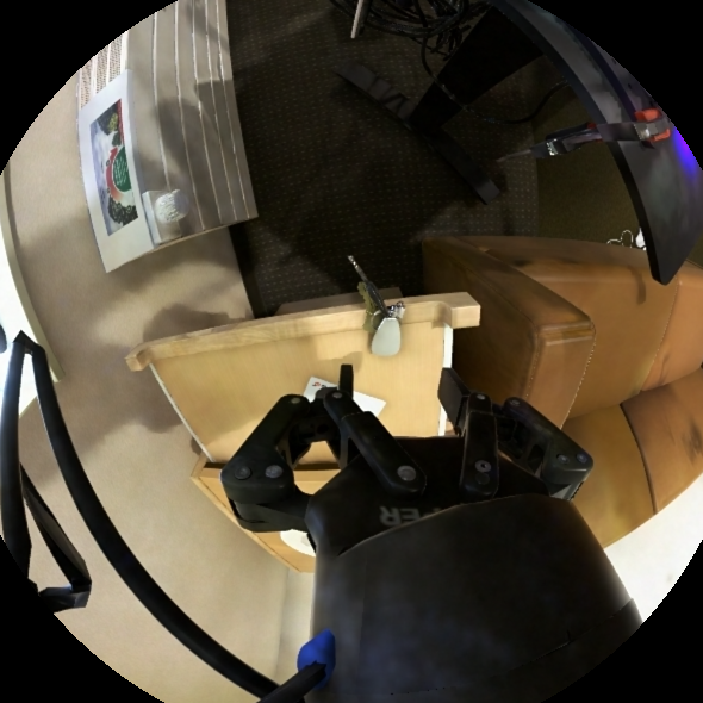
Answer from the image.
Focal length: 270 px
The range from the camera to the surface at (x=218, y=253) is 66.1 cm.
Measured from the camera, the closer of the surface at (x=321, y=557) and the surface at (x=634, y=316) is the surface at (x=321, y=557).
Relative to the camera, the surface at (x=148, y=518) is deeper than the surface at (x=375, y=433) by 21.3 cm.
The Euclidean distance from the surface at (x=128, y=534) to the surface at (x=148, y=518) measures 5.4 cm.
